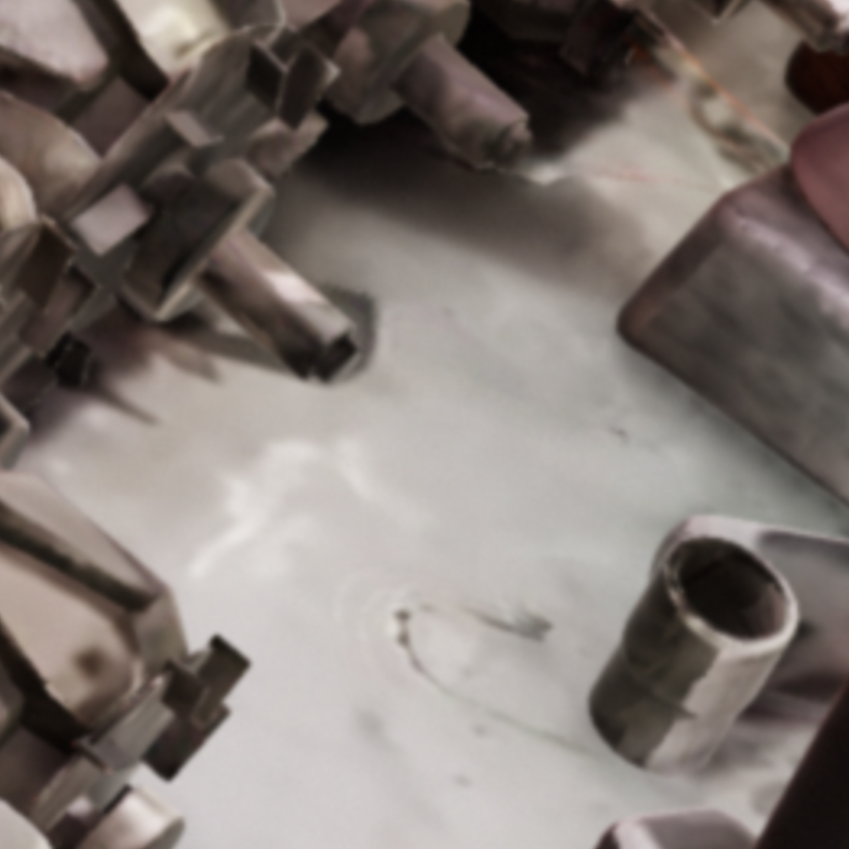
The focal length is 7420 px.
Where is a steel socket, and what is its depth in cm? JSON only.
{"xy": [675, 730], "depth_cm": 144.7}
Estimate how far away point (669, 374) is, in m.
1.540
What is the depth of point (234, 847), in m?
1.399
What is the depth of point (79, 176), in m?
1.406
